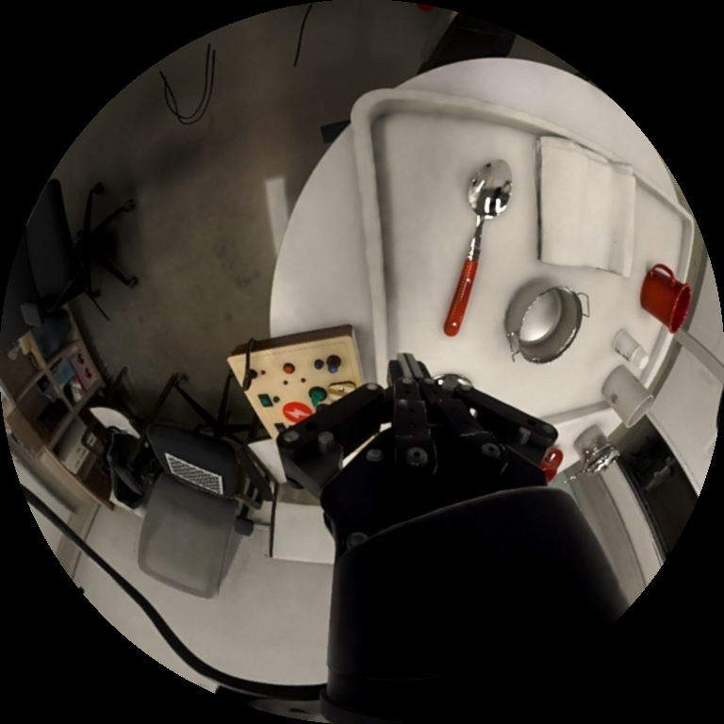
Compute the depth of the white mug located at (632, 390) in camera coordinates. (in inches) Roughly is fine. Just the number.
10
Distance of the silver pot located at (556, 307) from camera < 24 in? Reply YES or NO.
YES
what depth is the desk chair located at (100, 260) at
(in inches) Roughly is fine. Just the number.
26
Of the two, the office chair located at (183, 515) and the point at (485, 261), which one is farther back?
office chair located at (183, 515)
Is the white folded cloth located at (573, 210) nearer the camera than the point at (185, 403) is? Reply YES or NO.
YES
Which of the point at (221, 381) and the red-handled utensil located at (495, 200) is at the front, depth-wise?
red-handled utensil located at (495, 200)
